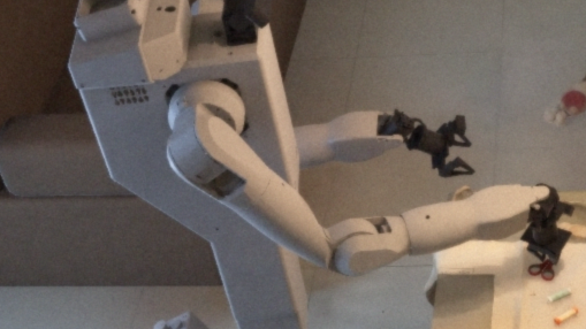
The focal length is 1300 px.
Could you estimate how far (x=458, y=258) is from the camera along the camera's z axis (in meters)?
3.103

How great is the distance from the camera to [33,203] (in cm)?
420.2

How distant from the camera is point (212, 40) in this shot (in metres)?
2.698

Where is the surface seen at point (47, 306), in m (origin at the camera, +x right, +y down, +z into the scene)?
(-0.816, 0.476, 4.404)

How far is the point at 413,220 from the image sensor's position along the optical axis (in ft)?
9.206

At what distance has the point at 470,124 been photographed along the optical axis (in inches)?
186.53

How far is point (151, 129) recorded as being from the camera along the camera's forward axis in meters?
2.767

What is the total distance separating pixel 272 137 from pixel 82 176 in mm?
1437

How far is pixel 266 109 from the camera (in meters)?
2.725

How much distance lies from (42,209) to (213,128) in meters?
1.744

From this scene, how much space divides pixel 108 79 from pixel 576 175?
2251 mm

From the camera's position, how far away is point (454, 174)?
10.381 ft

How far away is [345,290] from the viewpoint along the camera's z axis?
4.212m

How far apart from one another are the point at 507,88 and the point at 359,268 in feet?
7.338

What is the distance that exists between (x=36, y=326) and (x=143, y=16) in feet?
6.430

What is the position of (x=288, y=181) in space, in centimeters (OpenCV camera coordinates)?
(-1.0, 3.7, 285.2)

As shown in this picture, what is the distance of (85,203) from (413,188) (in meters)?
1.134

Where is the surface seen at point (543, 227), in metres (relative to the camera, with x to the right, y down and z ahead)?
(0.564, 0.140, 2.894)
